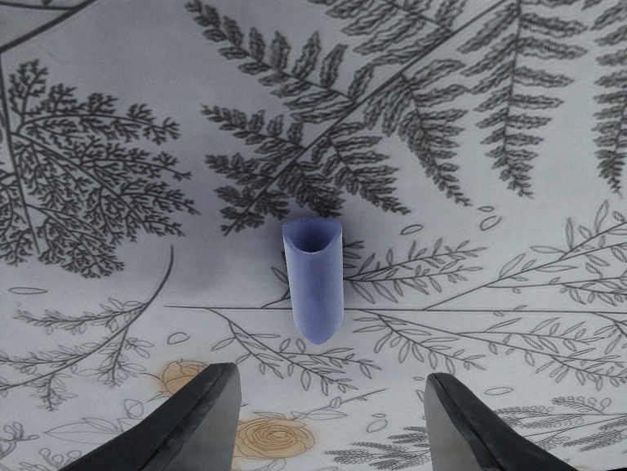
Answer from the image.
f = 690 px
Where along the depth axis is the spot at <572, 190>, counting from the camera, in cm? 14.2 centimeters.
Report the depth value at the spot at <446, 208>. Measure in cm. 14.7 centimeters.
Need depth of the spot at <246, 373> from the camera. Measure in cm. 19.4 centimeters.
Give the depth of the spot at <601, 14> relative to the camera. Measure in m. 0.115 meters.
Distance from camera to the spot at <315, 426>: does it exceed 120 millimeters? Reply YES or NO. YES.
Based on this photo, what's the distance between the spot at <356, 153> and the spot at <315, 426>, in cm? 10.8 centimeters.
